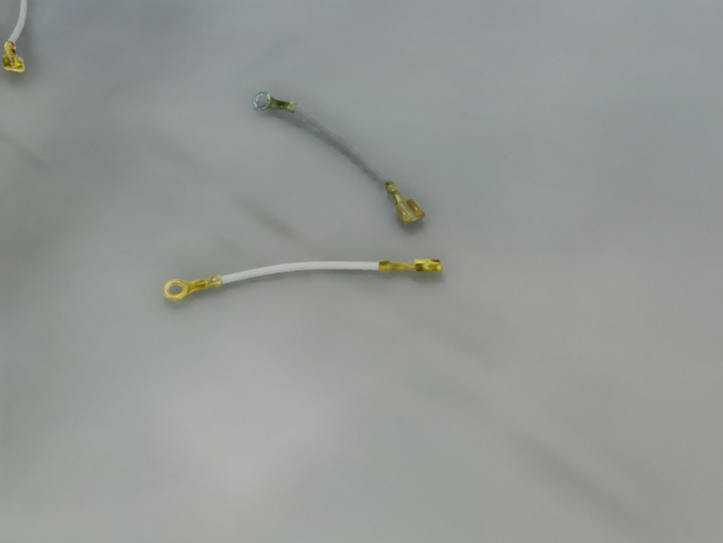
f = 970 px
Query: Is the spot at (303, 264) or is the spot at (18, 23) the farther one from the camera? Reply in plain English.
Result: The spot at (18, 23) is the farther one.
Query: I want to know how far the grey-white wire @ (409, 206) is from the camera. Reply in plain English.
Result: The grey-white wire @ (409, 206) sits about 296 mm away.
Query: How far does the white wire @ (232, 277) sit from the grey-white wire @ (409, 206)? Reply in plain English.
Result: My estimate is 58 mm.
Query: Tell me the distance between the camera and the white wire @ (232, 277). Reply in plain English.
Result: That's 282 mm.
Query: How far is the spot at (383, 268) from the spot at (282, 268)? Reply in plain English.
Result: I get 29 mm.
